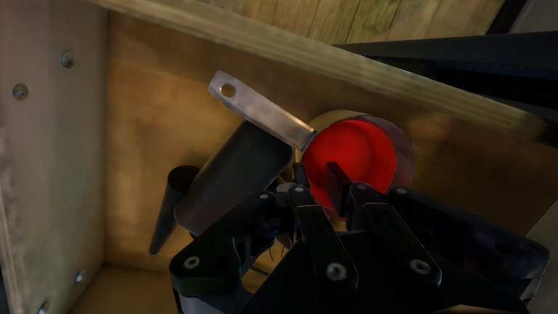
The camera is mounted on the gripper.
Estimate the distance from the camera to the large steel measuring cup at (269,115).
Approx. 15.8 centimeters
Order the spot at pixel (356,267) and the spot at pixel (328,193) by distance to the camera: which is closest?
The spot at pixel (356,267)
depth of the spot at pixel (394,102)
Approx. 20.3 centimeters
